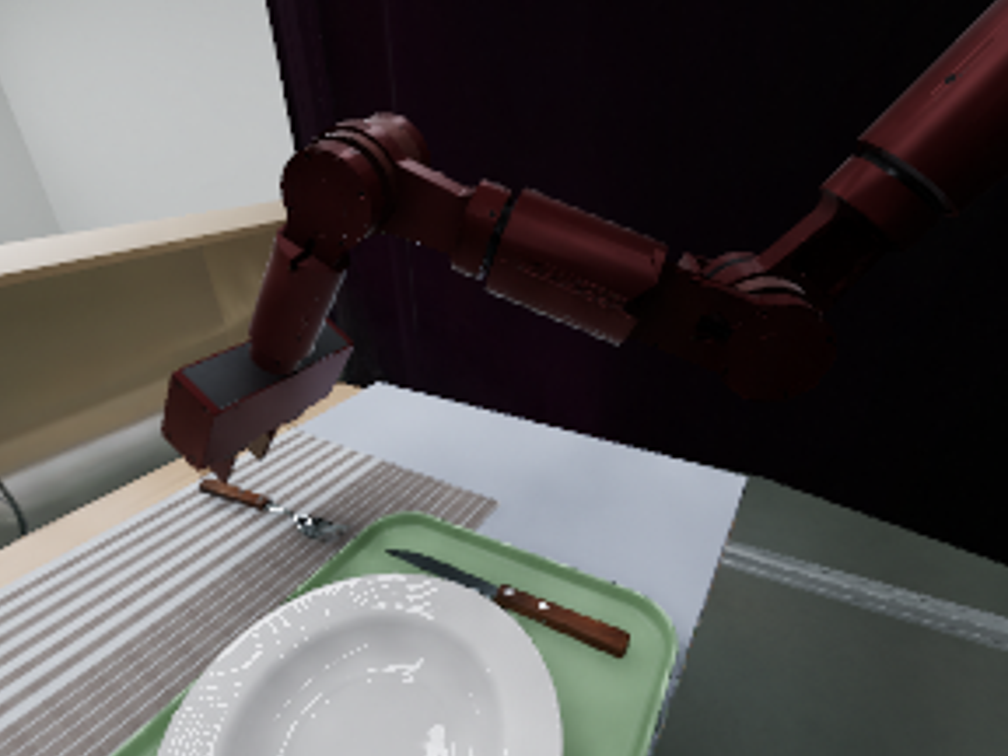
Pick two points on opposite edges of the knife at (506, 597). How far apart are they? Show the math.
Actual span ≈ 20.7 cm
Edges: (385, 549), (629, 647)
Span in pixels = √((629 − 385)² + (647 − 549)²) = 263 px
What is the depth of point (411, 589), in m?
0.373
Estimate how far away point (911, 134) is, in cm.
29.1
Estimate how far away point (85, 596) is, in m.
0.436
